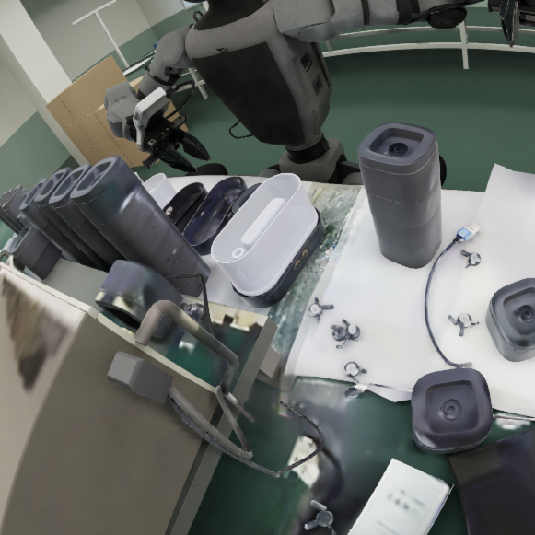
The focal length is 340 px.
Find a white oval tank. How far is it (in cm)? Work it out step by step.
Pixel: (272, 218)
Edges: (233, 287), (308, 197)
Span in pixels = √((308 − 233)² + (287 − 197)²) = 117 px
Real span ≈ 16.3 cm
Depth = focal length × real span / span in pixels = 340 × 16.3 / 117 = 47.4 cm
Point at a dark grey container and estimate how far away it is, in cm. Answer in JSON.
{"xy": [145, 248], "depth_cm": 42.0}
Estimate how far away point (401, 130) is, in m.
0.346
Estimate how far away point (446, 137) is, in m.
1.756
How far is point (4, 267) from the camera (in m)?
0.251
